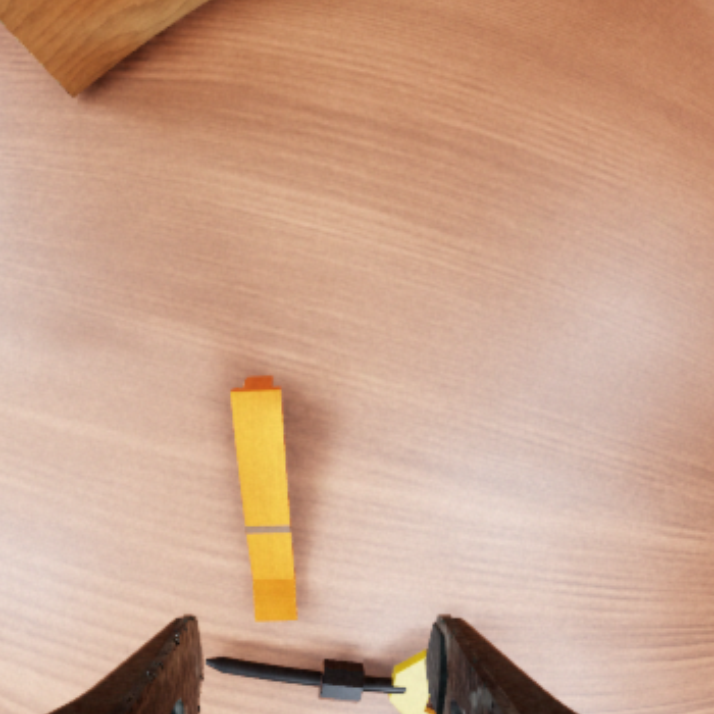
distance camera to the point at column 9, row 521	152 millimeters
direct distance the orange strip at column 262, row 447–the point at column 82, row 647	110 millimeters
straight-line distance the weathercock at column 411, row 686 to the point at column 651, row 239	182 millimeters
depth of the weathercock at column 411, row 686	154 millimeters
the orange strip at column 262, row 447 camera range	144 millimeters
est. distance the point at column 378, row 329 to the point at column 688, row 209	134 millimeters
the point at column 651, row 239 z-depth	171 millimeters
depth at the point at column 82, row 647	154 millimeters
